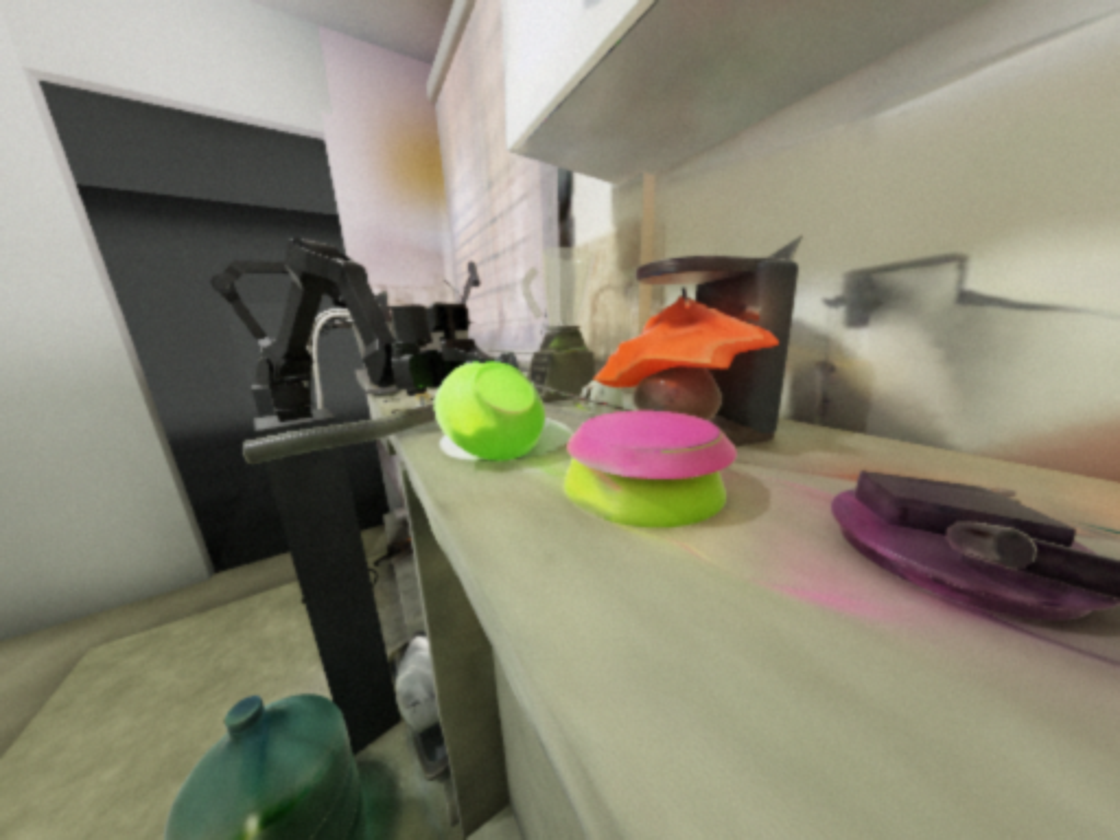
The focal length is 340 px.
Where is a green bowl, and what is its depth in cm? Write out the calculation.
Pixel: (510, 403)
Edge pixels: (435, 412), (544, 412)
Apparent size = 544 - 435 = 109 px
Physical size ≈ 14.5 cm
Distance from the camera = focal length × physical size / apparent size = 340 × 14.5 / 109 = 45.2 cm
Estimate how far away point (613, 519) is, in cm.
31.6
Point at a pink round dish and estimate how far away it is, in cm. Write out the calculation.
Pixel: (646, 440)
Edge pixels: (567, 445), (732, 445)
Apparent size = 732 - 567 = 165 px
Physical size ≈ 16.6 cm
Distance from the camera = focal length × physical size / apparent size = 340 × 16.6 / 165 = 34.2 cm
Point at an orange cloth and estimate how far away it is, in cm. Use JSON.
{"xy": [707, 346], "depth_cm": 42.8}
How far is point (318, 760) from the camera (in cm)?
66.4
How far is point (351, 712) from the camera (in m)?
0.922
